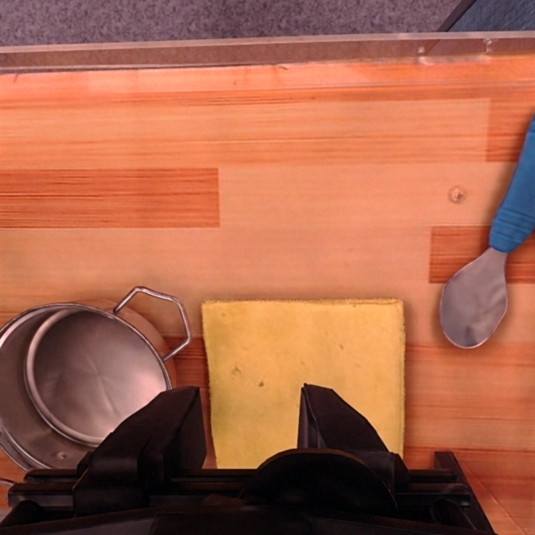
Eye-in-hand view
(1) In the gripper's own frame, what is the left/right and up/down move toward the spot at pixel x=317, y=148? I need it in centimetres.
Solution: 3.0 cm right / 10.5 cm up
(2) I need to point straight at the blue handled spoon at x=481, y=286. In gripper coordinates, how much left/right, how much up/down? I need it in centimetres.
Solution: 11.5 cm right / 3.4 cm up
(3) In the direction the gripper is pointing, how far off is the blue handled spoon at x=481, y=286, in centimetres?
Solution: 8.6 cm
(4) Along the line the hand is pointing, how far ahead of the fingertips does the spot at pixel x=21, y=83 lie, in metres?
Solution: 0.094 m
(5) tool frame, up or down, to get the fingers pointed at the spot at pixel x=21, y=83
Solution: up
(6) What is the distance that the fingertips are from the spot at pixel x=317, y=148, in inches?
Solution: 5.5 in
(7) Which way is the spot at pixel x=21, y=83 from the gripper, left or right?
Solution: left
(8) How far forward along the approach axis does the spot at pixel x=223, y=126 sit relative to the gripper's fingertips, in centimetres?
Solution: 8.9 cm
